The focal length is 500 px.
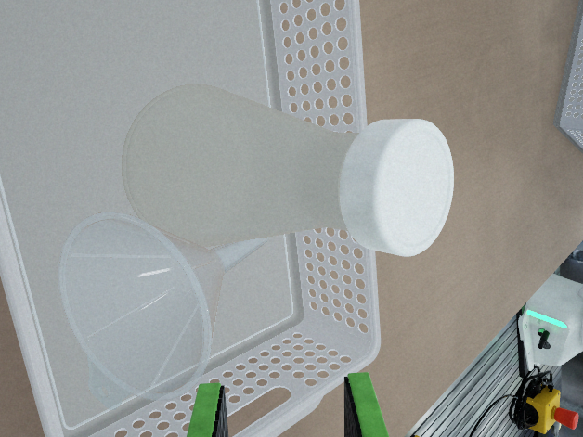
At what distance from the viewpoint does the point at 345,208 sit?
18.9 centimetres

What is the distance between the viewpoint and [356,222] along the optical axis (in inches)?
7.42

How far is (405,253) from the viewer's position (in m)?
0.194

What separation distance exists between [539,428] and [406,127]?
1124mm

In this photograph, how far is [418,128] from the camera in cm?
18.8

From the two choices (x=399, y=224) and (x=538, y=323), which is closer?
(x=399, y=224)

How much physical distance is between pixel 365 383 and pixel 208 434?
0.150ft

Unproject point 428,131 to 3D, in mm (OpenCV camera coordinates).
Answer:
(54, -34, 193)

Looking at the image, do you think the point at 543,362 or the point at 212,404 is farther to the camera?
the point at 543,362

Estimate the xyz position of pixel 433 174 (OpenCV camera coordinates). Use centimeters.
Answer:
(5.8, -1.8, 20.1)

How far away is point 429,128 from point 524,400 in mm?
1016

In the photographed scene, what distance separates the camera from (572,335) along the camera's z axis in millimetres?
962

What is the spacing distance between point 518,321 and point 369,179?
955 millimetres

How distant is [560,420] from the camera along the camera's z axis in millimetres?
1054

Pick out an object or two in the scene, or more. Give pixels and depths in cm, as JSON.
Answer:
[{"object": "small white round lid", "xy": [408, 173], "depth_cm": 18.9}, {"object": "clear plastic funnel", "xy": [117, 317], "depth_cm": 28.6}]

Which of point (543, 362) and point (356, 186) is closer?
point (356, 186)

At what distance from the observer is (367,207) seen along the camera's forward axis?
0.181m

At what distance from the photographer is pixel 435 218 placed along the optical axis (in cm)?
20.6
